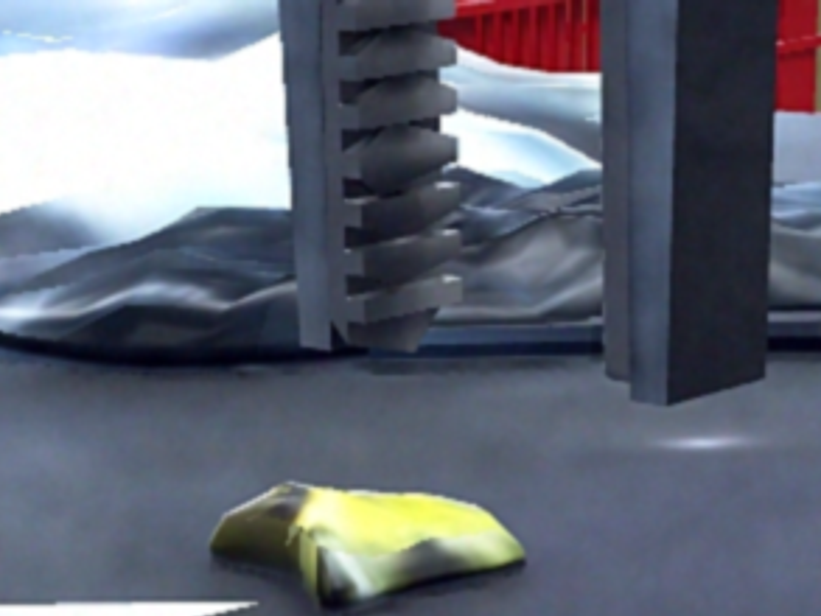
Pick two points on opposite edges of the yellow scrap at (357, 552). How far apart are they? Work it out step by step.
True size ≈ 4.0 cm
Edge pixels: (210, 540), (523, 567)
Size in the image = √((523 − 210)² + (567 − 540)²) = 314 px
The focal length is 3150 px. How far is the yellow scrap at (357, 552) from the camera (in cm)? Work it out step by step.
Distance from the camera = focal length × true size / size in the image = 3150 × 4.0 / 314 = 40.1 cm
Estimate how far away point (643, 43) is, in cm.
23.3
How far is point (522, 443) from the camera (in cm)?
46.4
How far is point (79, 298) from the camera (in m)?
0.534
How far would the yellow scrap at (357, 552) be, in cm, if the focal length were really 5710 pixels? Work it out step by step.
Distance from the camera = focal length × true size / size in the image = 5710 × 4.0 / 314 = 72.7 cm
